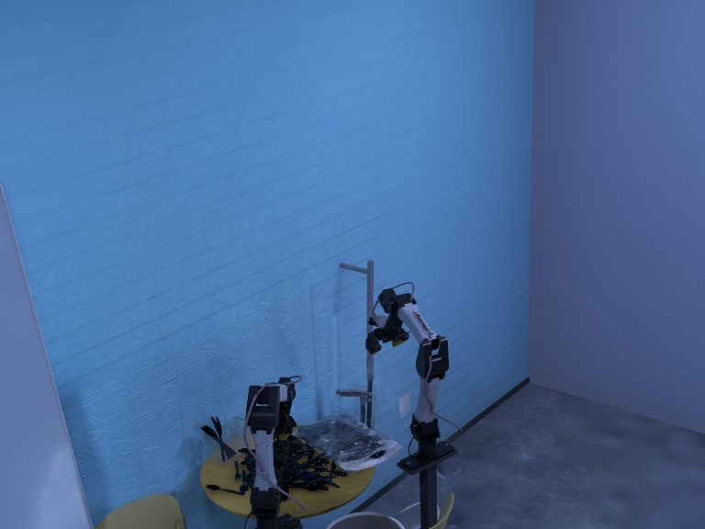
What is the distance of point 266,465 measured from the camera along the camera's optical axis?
3.240 metres

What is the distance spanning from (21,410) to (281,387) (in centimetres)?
81.0

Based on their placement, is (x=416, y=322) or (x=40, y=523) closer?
(x=40, y=523)

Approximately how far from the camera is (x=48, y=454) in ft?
9.998

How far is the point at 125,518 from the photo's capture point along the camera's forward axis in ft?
11.239

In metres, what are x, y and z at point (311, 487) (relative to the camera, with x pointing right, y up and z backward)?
(-0.134, -0.729, -3.514)

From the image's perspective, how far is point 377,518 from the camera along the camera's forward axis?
4.072 metres

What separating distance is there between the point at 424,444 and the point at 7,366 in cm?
141.8

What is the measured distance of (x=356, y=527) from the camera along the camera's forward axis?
13.414ft

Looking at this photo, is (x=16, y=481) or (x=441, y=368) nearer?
(x=16, y=481)

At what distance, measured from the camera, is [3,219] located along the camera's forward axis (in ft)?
9.542

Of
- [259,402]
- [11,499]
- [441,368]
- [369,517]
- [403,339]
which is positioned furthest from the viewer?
[369,517]

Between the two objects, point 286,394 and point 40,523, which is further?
point 286,394

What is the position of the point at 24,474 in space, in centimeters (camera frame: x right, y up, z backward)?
(-91.2, -58.3, -298.4)

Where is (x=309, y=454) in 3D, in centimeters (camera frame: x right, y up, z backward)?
(-14.8, -65.8, -372.6)

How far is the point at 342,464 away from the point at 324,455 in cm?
9.9

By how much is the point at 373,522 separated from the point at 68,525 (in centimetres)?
134.4

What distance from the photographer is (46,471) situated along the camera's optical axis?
9.986 ft

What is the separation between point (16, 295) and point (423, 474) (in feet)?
5.000

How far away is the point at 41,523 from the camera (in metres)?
3.035

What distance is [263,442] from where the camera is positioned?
3.223m

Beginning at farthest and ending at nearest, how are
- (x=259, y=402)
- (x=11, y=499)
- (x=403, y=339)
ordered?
(x=403, y=339) > (x=259, y=402) > (x=11, y=499)

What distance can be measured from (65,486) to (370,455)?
1.058 meters
